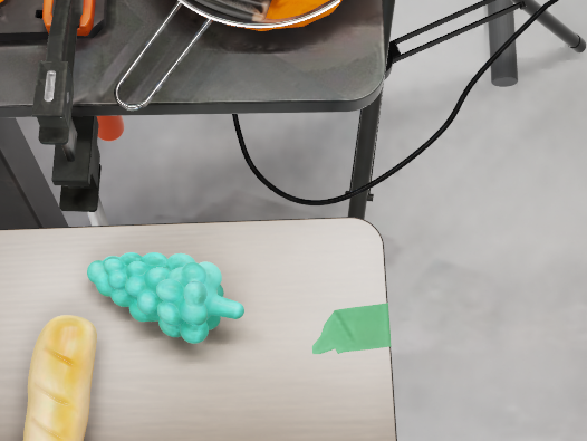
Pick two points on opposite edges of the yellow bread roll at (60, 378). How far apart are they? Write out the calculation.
True size: about 3.2 cm
Endpoints: (29, 375), (91, 382)
Size in the image = sqrt((91 - 29)^2 + (382 - 375)^2) = 62 px
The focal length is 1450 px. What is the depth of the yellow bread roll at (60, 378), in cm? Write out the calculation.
Depth = focal length * true size / size in the image = 1450 * 3.2 / 62 = 74.8 cm
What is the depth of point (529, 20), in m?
1.321
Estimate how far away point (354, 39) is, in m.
0.813
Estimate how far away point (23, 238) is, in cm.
79.4
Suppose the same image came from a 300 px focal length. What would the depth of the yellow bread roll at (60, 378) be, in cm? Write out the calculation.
Depth = focal length * true size / size in the image = 300 * 3.2 / 62 = 15.5 cm
